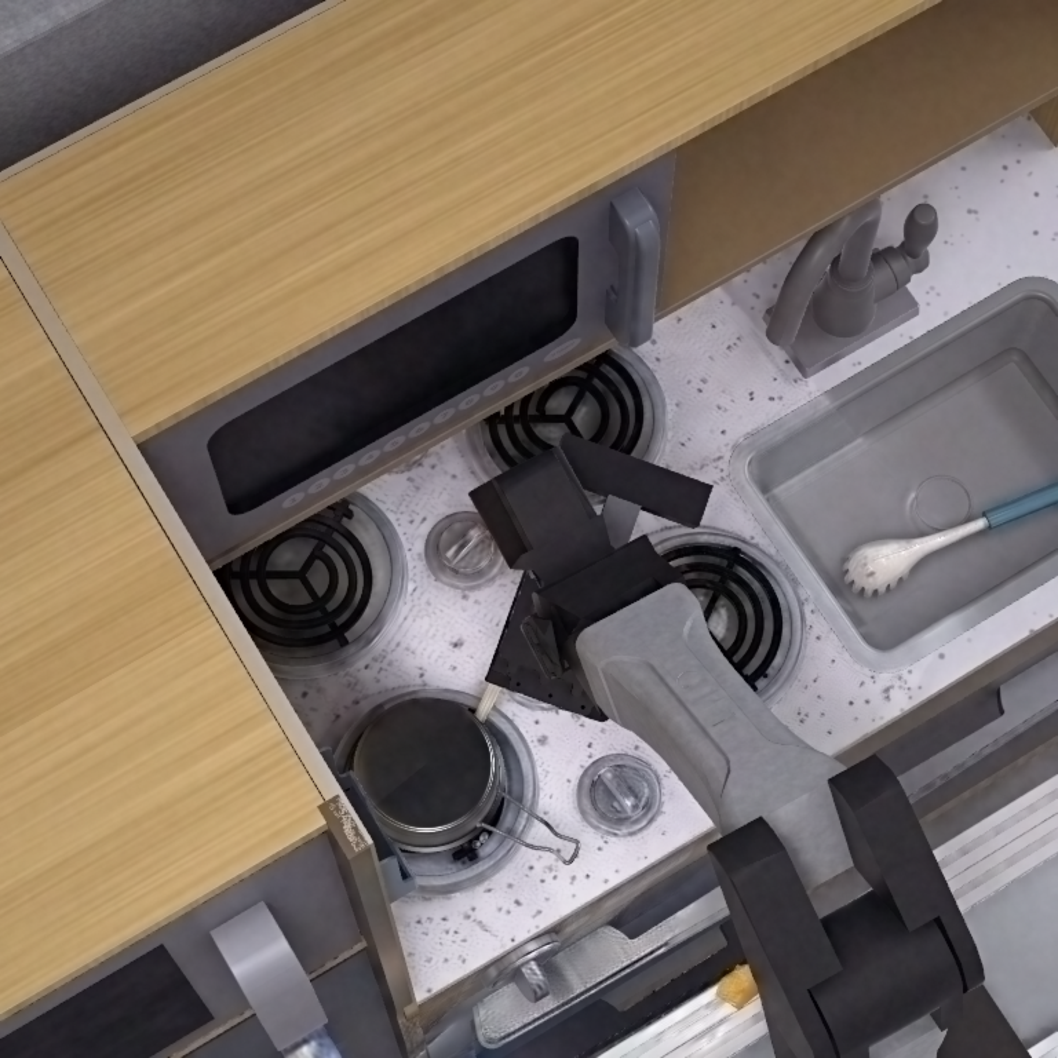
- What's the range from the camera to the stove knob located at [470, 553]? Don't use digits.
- One hundred seventy-three centimetres
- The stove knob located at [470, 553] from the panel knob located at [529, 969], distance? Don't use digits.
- Twenty-seven centimetres
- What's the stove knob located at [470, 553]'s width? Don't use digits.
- Four centimetres
